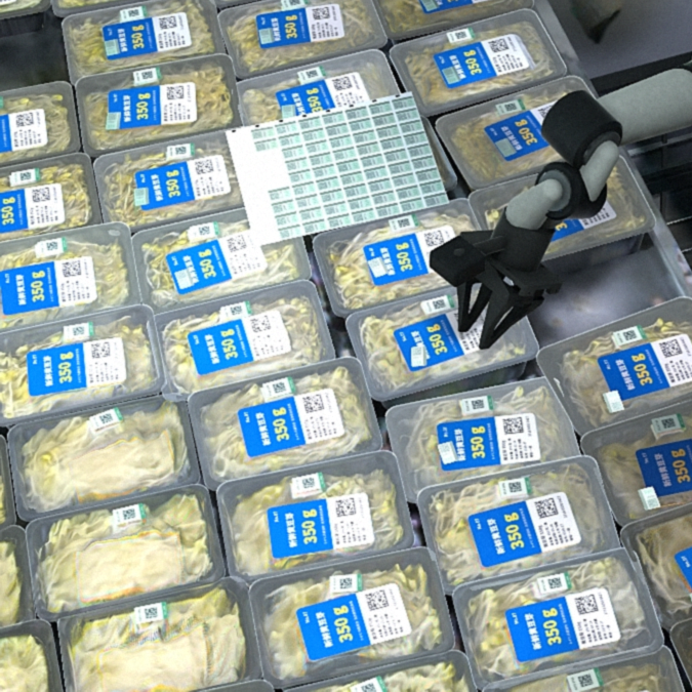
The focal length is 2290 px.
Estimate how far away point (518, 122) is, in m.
2.58
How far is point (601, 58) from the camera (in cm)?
290.2
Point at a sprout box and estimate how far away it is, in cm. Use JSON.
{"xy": [109, 643], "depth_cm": 216.7}
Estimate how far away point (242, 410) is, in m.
2.34
